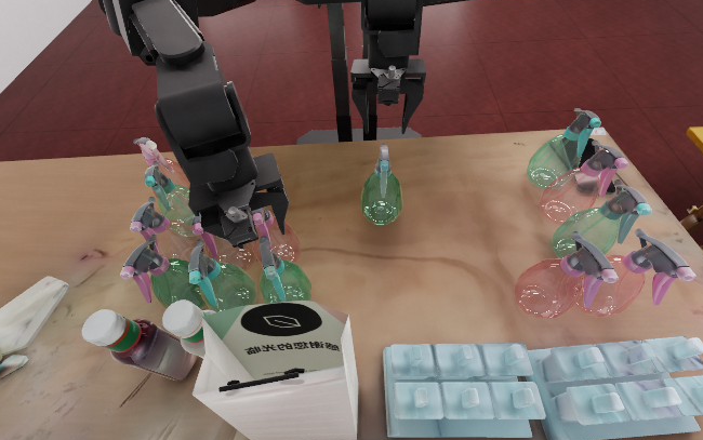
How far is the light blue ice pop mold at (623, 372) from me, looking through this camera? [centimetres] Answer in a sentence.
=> That's 44.8 centimetres.
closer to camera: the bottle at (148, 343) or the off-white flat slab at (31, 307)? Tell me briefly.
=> The bottle, it seems.
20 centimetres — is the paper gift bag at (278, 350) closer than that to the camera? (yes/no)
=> No.
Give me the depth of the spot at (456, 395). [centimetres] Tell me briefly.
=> Looks like 44.0 centimetres.
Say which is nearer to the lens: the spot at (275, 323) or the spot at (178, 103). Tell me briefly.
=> The spot at (178, 103), it seems.
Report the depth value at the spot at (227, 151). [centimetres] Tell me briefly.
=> Looks like 32.1 centimetres.
